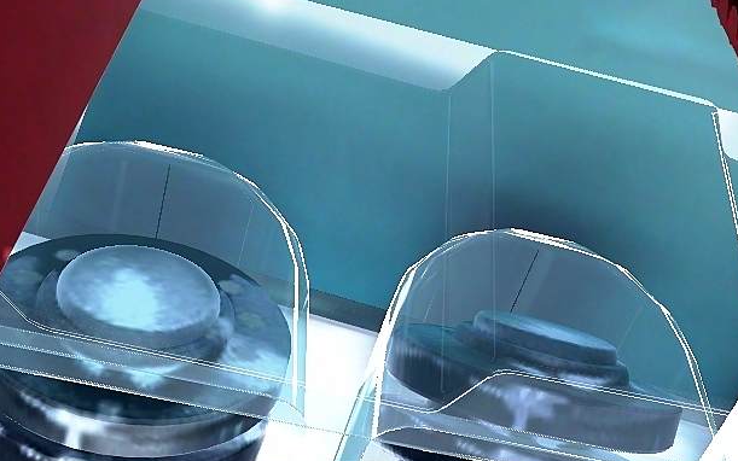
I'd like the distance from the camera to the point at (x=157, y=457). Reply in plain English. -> Roughly 14.1 centimetres from the viewpoint.
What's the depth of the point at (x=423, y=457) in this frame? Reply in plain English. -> Depth: 14.8 centimetres.
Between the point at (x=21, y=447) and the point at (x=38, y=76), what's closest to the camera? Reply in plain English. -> It's the point at (x=38, y=76).
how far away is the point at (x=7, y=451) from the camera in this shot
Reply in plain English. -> Approximately 14.1 centimetres.
